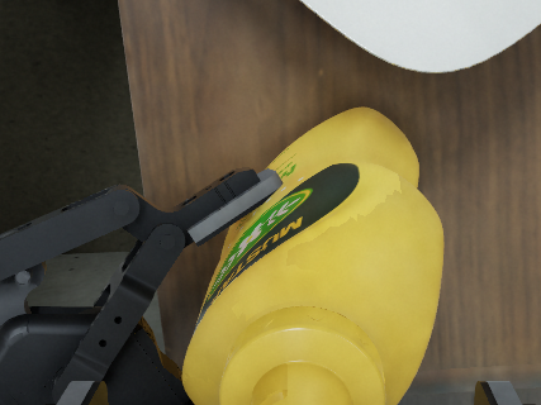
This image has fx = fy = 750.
From the lens, the yellow mustard bottle at (x=326, y=208) is about 21 cm away.
From the lens, point (x=119, y=379) is about 26 cm away.
From the lens, point (x=101, y=66) is about 122 cm away.
From the lens, point (x=432, y=133) is about 33 cm away.
